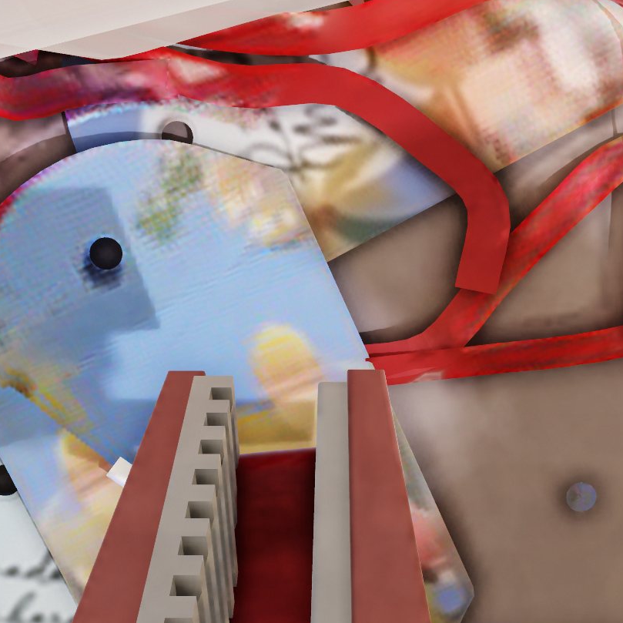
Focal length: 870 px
- Say the depth of point (98, 622).
1: 0.033 m
2: 0.063 m
- 2
- What is the depth value of point (12, 338)?
1: 0.081 m
2: 0.132 m
- 2
- Between point (98, 622) and point (427, 231), what's the distance?
1: 0.184 m
2: 0.089 m
- 2
- What is the distance between the camera and point (20, 473)?
1: 0.065 m
2: 0.016 m
3: 0.133 m
4: 0.032 m
- 3
- Does point (427, 231) sit beyond the 0.06 m mark from the camera?
1: Yes
2: No
- 1
- So is point (122, 235) further from the camera than 0.09 m, would you say?
1: Yes
2: No
- 1
